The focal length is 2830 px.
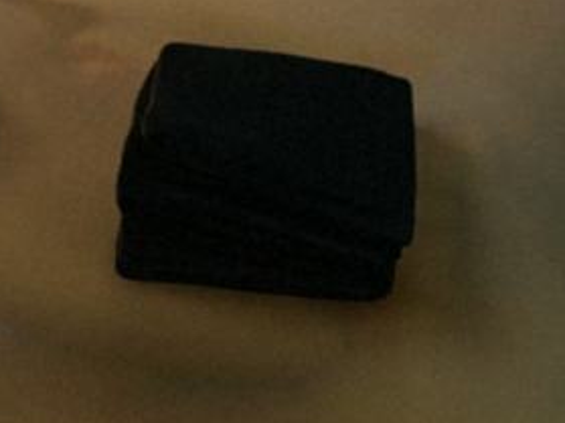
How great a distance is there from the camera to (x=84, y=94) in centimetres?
195.0

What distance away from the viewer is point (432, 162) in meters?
1.90

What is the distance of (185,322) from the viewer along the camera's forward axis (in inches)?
70.97

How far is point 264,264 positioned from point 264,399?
90mm

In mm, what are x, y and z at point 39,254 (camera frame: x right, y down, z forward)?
(-158, 28, 1846)

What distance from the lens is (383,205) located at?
1.76 m

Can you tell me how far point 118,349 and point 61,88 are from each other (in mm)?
244

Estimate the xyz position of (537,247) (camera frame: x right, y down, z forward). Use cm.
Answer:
(16.7, 2.4, 184.4)

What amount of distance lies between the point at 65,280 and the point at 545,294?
1.014 feet

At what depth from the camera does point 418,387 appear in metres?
1.76

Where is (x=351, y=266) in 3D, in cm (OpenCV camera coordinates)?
(4.3, 3.4, 177.8)

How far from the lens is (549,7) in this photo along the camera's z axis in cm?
200.7

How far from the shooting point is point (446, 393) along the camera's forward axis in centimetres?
175.8

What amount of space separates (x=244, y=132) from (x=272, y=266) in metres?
0.09

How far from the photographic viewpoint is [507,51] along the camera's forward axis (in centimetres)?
197.5

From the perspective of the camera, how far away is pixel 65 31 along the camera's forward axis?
2.00 m
